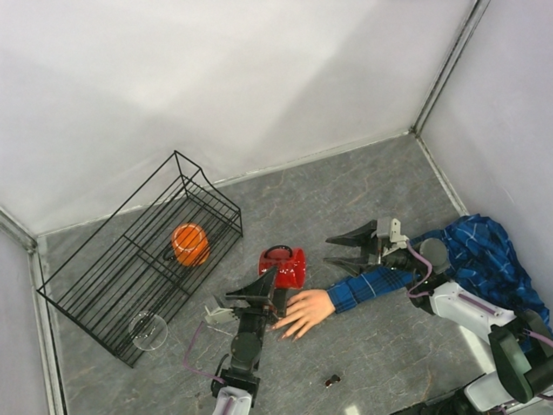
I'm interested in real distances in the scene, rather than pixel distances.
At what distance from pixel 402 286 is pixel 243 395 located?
20.49 inches

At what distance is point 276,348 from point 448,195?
0.677m

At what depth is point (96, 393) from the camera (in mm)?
1157

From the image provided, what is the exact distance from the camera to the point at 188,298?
1.247 meters

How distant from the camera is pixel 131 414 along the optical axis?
3.738 ft

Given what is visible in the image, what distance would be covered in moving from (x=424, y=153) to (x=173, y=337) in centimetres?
90.8

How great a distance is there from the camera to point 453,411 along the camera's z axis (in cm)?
113.3

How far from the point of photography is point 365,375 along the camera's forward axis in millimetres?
1194

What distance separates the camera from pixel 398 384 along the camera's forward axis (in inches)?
46.75

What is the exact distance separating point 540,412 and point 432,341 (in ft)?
0.926

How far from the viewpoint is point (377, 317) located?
1258mm

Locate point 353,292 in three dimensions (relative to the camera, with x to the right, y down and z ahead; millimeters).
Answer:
(191, 209, 1223)

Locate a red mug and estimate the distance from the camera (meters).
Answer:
[289, 269], 1.038 meters

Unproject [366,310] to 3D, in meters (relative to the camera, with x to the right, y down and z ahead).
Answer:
(0.229, 0.263, 1.264)

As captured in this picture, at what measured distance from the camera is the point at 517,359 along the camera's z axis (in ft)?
2.635

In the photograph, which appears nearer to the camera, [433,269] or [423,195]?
[433,269]

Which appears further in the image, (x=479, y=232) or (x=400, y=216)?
(x=400, y=216)

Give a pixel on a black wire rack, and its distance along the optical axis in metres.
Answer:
(116, 353), 1.034 metres

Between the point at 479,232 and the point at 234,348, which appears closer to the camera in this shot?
the point at 234,348
